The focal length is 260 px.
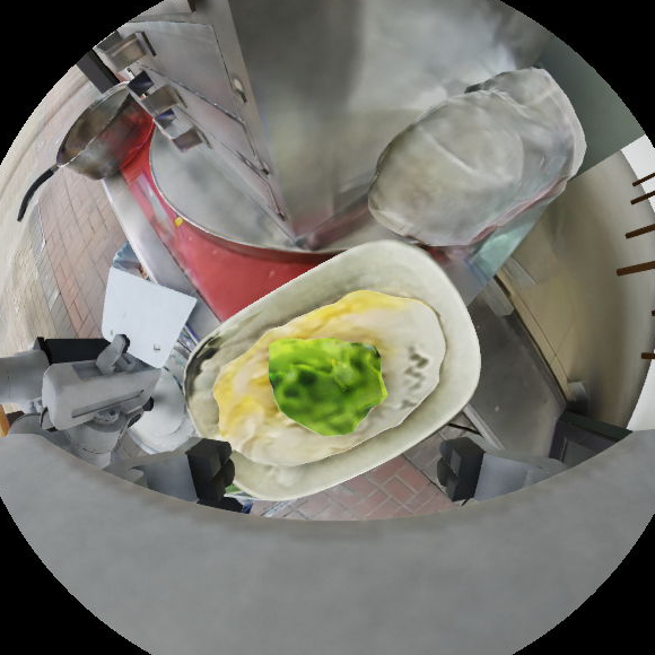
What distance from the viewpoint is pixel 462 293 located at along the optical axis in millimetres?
258

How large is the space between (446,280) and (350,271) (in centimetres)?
6.2

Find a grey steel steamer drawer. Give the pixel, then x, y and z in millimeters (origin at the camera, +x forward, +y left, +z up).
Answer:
(219, 90), at (68, 46, 100)

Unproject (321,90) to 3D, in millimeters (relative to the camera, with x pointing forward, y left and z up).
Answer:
(74, 3, 99)

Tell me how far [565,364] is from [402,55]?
5.207ft

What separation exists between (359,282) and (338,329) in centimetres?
3.8

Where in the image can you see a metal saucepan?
(134, 123)

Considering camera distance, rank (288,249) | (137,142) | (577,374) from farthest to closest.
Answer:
(577,374) > (137,142) > (288,249)

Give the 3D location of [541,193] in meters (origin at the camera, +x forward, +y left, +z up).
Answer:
(0.125, -0.160, 0.102)

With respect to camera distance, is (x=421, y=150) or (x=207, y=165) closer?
(x=421, y=150)

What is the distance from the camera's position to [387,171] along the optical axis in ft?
0.445

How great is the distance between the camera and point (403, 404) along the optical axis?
0.481ft

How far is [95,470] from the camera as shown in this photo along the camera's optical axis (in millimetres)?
33

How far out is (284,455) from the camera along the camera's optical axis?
14.6 centimetres

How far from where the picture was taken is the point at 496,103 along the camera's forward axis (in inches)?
3.33

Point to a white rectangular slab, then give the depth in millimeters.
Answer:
[149,323], 239 millimeters

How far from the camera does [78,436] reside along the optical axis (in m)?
0.192

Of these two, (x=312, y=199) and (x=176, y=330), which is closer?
(x=312, y=199)

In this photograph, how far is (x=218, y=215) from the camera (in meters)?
0.227

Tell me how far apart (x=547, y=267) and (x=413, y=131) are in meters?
1.427
